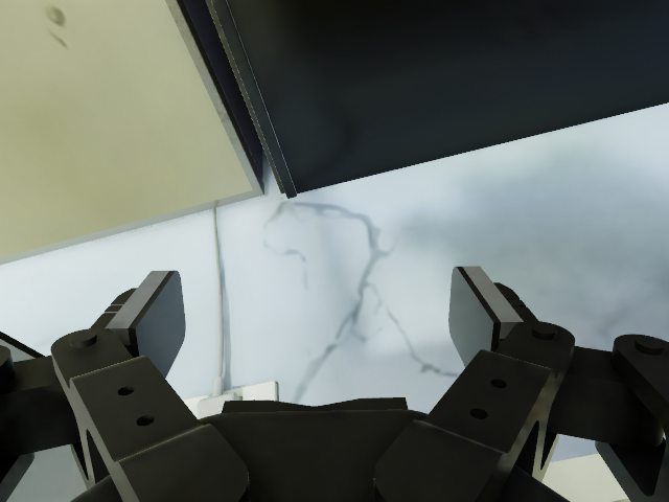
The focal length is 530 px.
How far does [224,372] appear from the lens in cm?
67.5

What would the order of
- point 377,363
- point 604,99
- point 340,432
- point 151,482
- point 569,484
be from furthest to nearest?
point 604,99
point 377,363
point 569,484
point 340,432
point 151,482

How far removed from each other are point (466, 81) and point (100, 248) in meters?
0.650

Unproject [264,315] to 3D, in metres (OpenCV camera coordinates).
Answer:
(-0.094, 0.087, 0.724)

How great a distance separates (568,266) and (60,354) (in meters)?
0.661

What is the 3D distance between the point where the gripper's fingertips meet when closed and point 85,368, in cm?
7.2

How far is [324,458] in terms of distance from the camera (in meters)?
0.077

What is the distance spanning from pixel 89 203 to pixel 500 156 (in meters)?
0.658

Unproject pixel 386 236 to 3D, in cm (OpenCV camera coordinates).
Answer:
(7.5, -2.0, 77.4)

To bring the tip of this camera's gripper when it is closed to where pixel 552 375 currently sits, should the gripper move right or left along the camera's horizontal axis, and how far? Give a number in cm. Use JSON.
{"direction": "right", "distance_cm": 4.1}

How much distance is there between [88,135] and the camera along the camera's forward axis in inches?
30.58

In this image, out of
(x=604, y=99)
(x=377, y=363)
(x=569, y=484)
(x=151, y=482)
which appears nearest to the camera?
(x=151, y=482)

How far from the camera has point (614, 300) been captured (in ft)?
2.032

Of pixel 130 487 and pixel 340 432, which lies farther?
pixel 340 432

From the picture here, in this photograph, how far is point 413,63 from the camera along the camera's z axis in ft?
2.450

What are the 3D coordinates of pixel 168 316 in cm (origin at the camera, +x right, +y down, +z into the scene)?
(-4.3, 1.7, 13.9)

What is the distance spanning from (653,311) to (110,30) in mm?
734

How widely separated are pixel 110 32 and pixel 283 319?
42.9 cm

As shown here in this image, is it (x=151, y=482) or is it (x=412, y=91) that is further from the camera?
(x=412, y=91)

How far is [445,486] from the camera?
0.198 ft

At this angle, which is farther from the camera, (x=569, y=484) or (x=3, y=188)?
(x=3, y=188)

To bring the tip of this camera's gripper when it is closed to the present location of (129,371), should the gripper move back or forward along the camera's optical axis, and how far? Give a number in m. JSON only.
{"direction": "back", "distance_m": 0.069}

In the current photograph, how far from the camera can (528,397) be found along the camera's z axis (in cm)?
8.0

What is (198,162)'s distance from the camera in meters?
0.826

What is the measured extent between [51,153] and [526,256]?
0.691 m

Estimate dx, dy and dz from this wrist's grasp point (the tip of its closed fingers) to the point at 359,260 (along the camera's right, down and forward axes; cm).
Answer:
(3.9, 0.1, 59.7)

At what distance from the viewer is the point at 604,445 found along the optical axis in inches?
4.26
